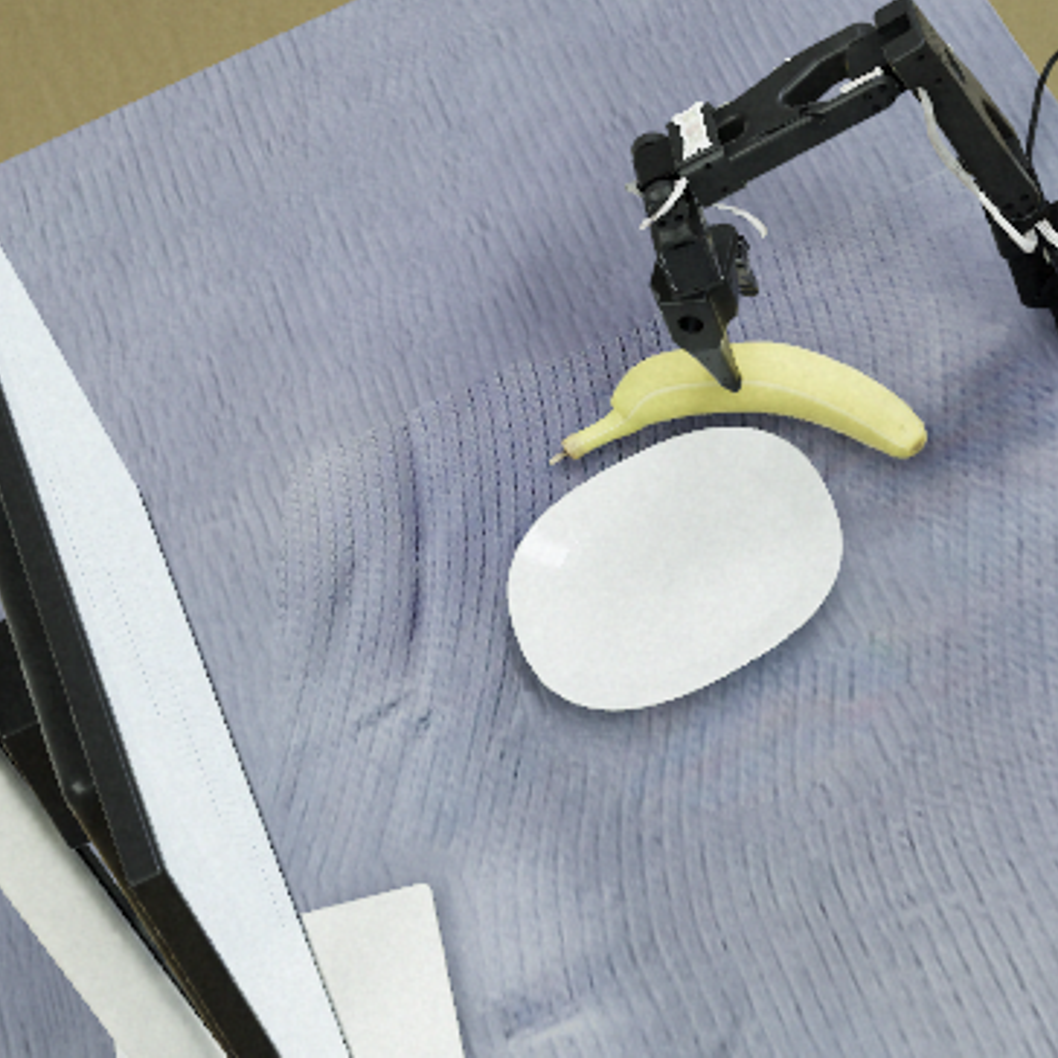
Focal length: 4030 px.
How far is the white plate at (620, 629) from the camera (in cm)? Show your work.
True span ≈ 20.1 cm
Edges: (520, 644), (827, 490)
Span in the image = √((827 - 520)² + (644 - 490)²) = 343 px
Depth = focal length × true span / span in the image = 4030 × 20.1 / 343 = 236.2 cm
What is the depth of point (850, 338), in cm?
246.4
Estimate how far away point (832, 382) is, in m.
2.390
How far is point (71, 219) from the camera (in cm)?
282.6
